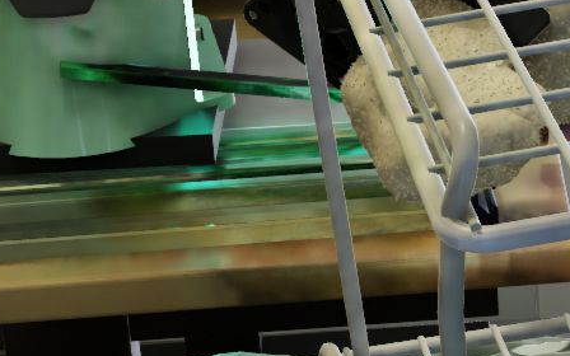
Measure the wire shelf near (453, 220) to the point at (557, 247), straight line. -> 0.78 m.
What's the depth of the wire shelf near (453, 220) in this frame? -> 0.47 m.
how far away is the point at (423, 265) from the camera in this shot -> 1.25 m.
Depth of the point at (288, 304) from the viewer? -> 1.29 m.
